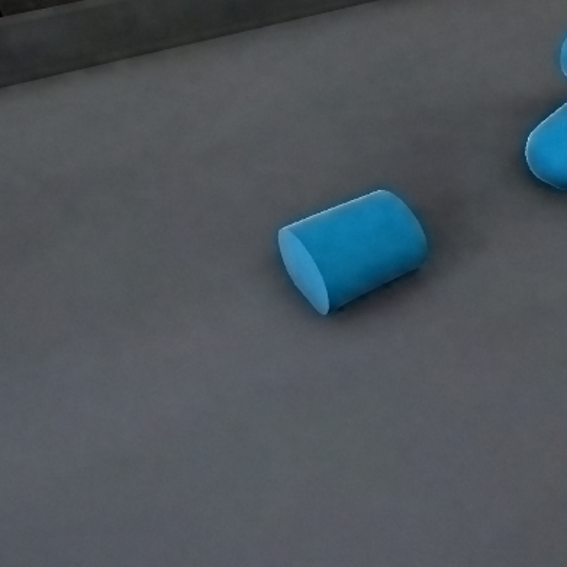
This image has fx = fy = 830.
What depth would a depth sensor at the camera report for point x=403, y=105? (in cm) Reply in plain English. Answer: 31.1cm from the camera.
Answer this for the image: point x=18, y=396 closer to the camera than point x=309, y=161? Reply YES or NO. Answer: YES.
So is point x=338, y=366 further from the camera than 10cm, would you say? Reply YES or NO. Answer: YES.
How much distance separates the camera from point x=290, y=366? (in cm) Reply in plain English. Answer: Somewhere near 22.1cm.
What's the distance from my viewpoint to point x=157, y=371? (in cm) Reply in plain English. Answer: Close to 22.6cm.
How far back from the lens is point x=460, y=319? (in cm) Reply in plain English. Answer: It's about 22.6cm away.
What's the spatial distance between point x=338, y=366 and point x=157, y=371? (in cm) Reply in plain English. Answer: About 4.8cm.
